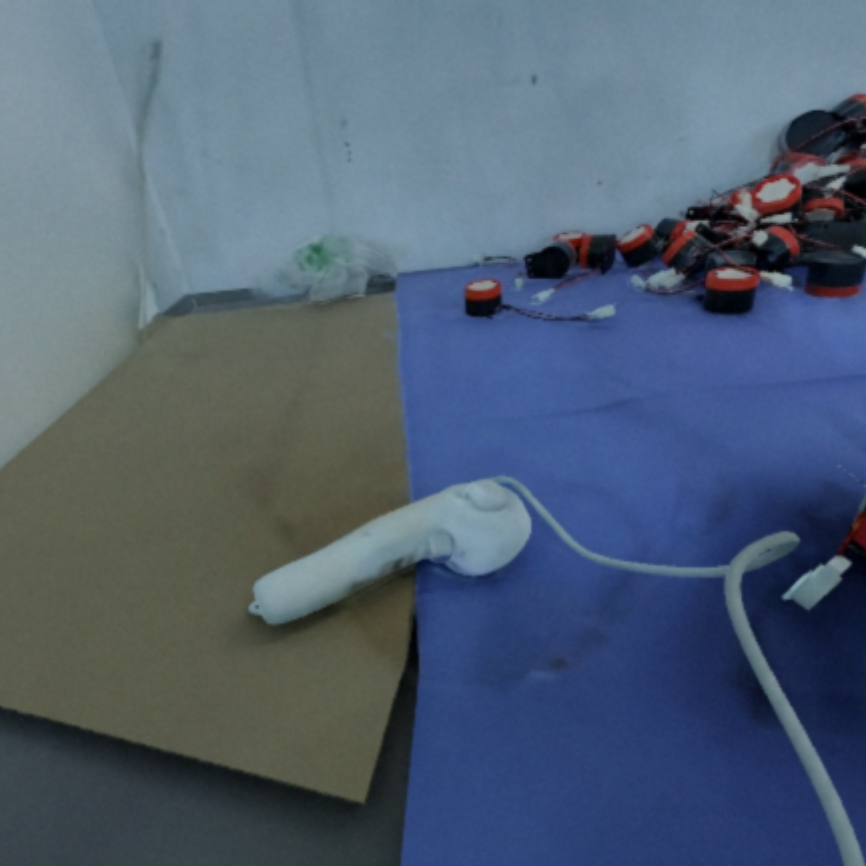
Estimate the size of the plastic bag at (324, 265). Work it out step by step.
Physical size ≈ 18.8 cm
Opposite edges: (274, 276), (382, 254)
Apparent size = √((382 - 274)² + (276 - 254)²) = 110 px
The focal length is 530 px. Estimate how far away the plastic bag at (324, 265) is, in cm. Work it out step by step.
Depth = focal length · physical size / apparent size = 530 · 18.8 / 110 = 90.6 cm
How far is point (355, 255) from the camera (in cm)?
89.0
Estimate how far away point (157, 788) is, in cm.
28.9
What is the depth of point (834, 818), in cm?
12.9
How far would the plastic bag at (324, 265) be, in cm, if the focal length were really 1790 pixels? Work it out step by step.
Depth = focal length · physical size / apparent size = 1790 · 18.8 / 110 = 305.9 cm
